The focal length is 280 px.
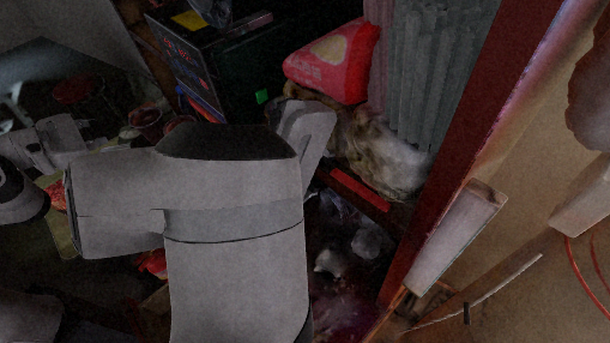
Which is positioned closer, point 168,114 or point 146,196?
point 146,196

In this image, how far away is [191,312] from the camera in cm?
16.6

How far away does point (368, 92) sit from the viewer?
0.336 m

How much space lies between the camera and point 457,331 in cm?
52.5

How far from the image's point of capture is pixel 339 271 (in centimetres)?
61.2

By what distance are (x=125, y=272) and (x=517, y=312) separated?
171.6 centimetres

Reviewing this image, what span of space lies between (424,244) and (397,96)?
0.168m

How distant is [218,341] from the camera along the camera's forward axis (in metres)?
0.159

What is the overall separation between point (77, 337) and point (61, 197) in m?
0.523

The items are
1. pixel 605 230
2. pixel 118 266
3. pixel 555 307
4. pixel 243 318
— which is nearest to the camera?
pixel 243 318

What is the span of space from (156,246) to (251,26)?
0.336 metres

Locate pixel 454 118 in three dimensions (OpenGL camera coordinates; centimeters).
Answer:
(10.7, 3.8, -19.9)

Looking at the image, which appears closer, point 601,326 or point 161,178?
point 161,178

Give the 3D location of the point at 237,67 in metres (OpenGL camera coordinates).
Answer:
(-0.099, 0.153, -0.428)

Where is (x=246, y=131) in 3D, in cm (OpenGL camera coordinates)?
(-3.6, 2.4, -17.6)

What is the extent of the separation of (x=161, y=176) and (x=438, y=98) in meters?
0.214

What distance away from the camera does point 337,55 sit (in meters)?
0.310

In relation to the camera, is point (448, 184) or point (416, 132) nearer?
point (448, 184)

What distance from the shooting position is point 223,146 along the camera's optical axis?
161 millimetres

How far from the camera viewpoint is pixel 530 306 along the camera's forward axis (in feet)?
1.124

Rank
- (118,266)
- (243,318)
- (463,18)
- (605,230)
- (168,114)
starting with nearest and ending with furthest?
(243,318) → (463,18) → (605,230) → (168,114) → (118,266)

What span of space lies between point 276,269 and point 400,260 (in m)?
0.265

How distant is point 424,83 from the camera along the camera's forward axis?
0.233 meters
